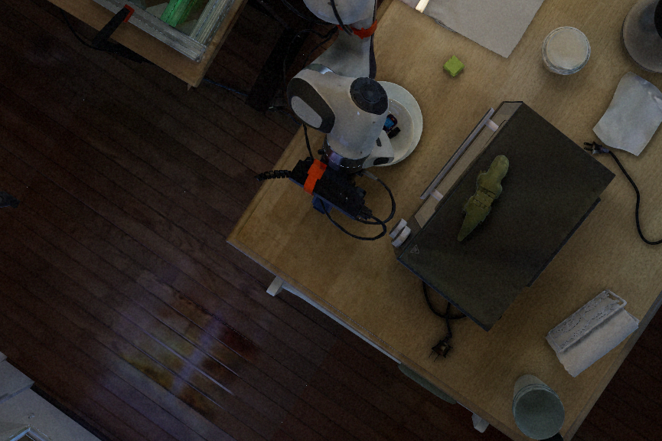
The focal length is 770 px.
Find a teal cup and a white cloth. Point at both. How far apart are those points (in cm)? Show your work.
Teal cup: pixel (533, 416), depth ≈ 146.6 cm
White cloth: pixel (629, 99), depth ≈ 153.1 cm
Offset across the image ≈ 63.8 cm
Depth offset = 153.1 − 146.6 = 6.5 cm
Straight-line distance = √(offset across the image² + depth offset²) = √(63.8² + 6.5²) = 64.1 cm
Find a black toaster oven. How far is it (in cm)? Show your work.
Pixel: (535, 186)
Edge pixels: (434, 290), (562, 133)
Size in the image = √((562 − 434)² + (290 − 133)²) = 203 px
True size ≈ 35.4 cm
Distance = focal length × true size / size in the image = 770 × 35.4 / 203 = 134.3 cm
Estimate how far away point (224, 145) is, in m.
2.532
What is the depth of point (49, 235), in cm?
257.4
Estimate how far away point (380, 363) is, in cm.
247.0
